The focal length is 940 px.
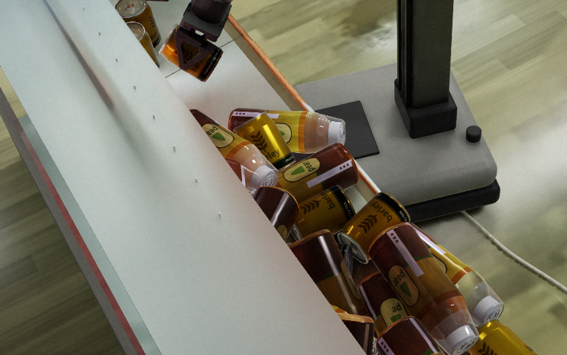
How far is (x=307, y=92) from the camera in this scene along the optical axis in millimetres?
2664

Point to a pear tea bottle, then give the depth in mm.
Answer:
[458,336], 1208 mm

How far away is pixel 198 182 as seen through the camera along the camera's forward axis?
112.2 cm

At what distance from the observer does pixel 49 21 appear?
133.2cm

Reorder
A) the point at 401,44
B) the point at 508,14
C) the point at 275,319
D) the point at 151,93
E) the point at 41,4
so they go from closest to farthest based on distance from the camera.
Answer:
the point at 275,319 → the point at 151,93 → the point at 41,4 → the point at 401,44 → the point at 508,14

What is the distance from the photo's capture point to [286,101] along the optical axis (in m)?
1.63

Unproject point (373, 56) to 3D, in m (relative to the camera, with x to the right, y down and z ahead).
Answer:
(0.285, -0.384, 3.001)

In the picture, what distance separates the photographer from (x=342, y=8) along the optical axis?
3158 millimetres

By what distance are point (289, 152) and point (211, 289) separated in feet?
1.59

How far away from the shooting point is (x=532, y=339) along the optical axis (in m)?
2.33

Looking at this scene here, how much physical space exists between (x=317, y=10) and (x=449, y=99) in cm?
83.6

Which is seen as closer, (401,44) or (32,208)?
(401,44)

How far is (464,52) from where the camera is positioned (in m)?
2.97

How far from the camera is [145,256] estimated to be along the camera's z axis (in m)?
1.06

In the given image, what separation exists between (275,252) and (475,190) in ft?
5.06

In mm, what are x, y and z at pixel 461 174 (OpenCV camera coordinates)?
(459, -9, 2439)

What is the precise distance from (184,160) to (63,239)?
5.302 ft

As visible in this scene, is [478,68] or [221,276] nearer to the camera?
[221,276]
